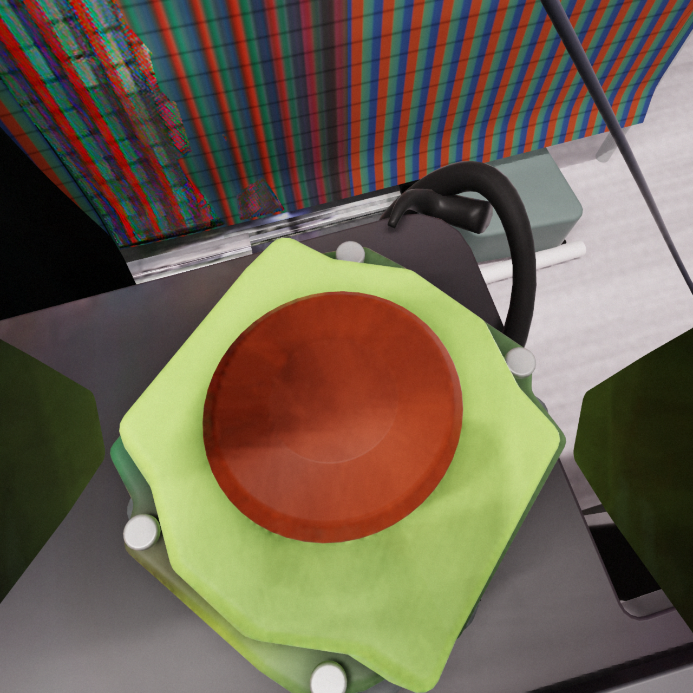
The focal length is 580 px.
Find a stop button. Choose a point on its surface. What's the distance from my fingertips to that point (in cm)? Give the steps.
Where the fingertips would meet: pixel (338, 421), depth ≈ 9.0 cm
Stop button: pixel (333, 511), depth ≈ 8.4 cm
Forward = object depth − fingertip depth = 8.4 − 9.0 = -0.6 cm
Right of the fingertips ≈ -0.1 cm
Down from the fingertips ≈ 1.2 cm
Straight-line distance = √(forward² + right² + down²) = √((-0.6)² + (-0.1)² + 1.2²) = 1.3 cm
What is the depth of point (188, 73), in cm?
69.9
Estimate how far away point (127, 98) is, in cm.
70.8
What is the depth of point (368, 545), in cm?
10.8
